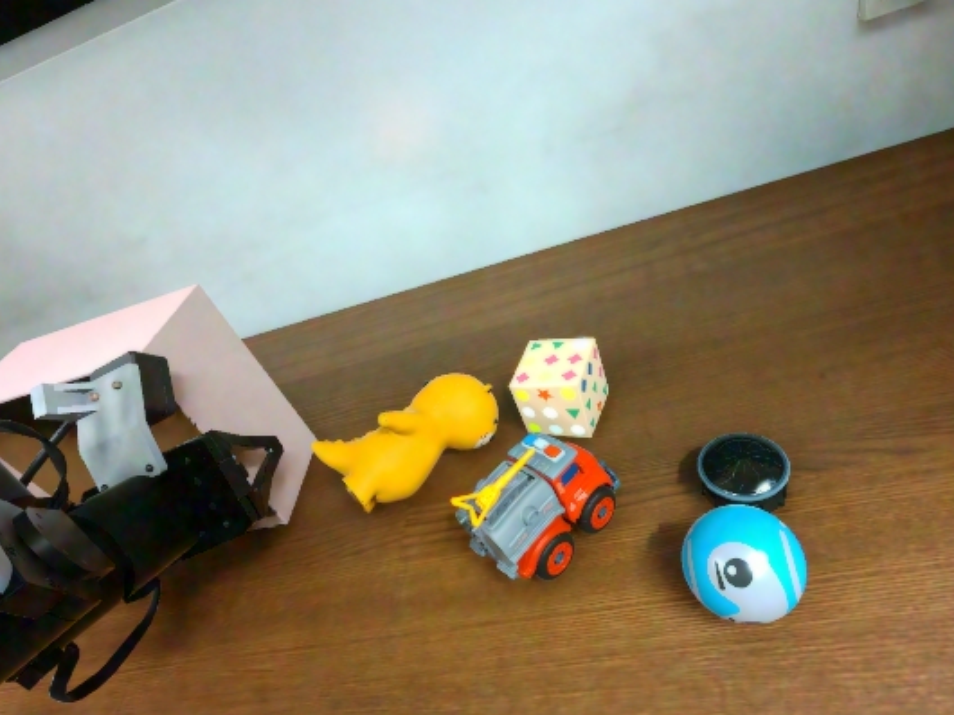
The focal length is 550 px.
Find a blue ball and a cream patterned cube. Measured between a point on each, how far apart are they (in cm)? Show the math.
Blue ball: at (742, 588), depth ~ 26.7 cm
Cream patterned cube: at (567, 393), depth ~ 41.1 cm
Gap in the image plane ~ 11.4 cm
Depth gap = 41.1 - 26.7 = 14.4 cm
Distance = sqrt(gap in the image plane**2 + depth gap**2) = sqrt(11.4**2 + 14.4**2) = 18.4 cm
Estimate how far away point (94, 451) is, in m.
0.34
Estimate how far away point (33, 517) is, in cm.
21.5
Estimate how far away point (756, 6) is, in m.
0.54
